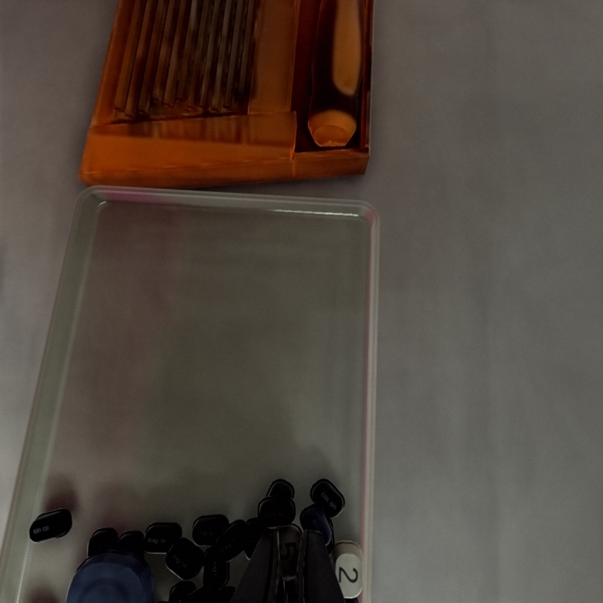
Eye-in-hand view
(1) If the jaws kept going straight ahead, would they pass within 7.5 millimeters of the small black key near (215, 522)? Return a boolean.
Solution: false
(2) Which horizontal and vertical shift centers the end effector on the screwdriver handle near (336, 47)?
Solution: 13 millimeters right / 122 millimeters up
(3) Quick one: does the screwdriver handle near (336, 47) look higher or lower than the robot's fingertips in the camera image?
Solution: higher
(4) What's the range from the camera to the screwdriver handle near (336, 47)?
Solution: about 106 millimeters
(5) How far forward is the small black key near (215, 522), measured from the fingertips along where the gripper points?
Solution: about 7 millimeters
